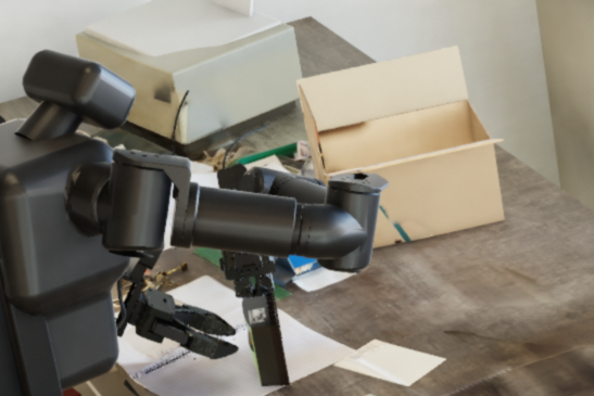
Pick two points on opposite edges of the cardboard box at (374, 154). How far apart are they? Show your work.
Real size ≈ 31.4 cm
Opposite edges: (313, 168), (488, 131)
Apparent size = √((488 - 313)² + (168 - 131)²) = 179 px
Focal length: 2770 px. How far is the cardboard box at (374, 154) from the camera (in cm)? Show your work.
Depth = focal length · real size / apparent size = 2770 · 31.4 / 179 = 485.9 cm
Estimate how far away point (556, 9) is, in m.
6.119
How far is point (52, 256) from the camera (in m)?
3.895
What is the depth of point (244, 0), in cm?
553.4
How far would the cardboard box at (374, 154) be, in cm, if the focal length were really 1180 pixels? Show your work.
Depth = focal length · real size / apparent size = 1180 · 31.4 / 179 = 207.0 cm
